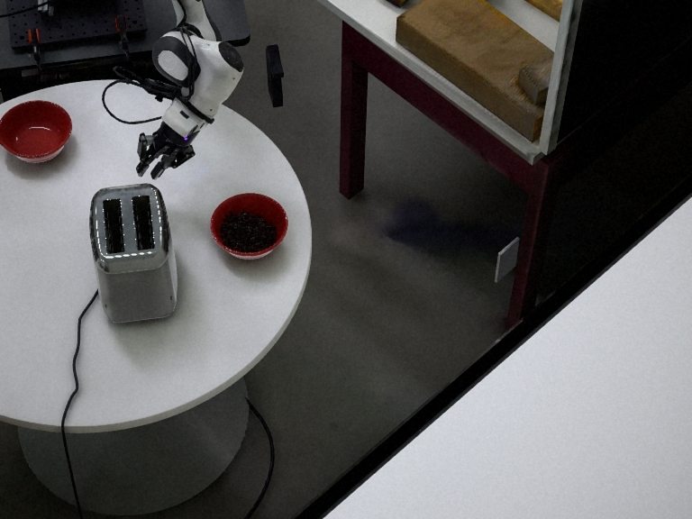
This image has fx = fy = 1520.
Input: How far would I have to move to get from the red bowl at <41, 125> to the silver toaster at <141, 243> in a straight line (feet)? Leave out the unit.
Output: 1.5
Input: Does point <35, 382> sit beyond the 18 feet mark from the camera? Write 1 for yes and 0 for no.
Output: 0
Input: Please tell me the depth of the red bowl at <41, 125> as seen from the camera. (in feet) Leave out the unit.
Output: 11.2
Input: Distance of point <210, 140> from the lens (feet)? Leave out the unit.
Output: 11.2
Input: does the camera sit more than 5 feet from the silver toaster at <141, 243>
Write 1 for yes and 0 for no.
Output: 1
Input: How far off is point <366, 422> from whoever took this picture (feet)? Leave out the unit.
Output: 12.7
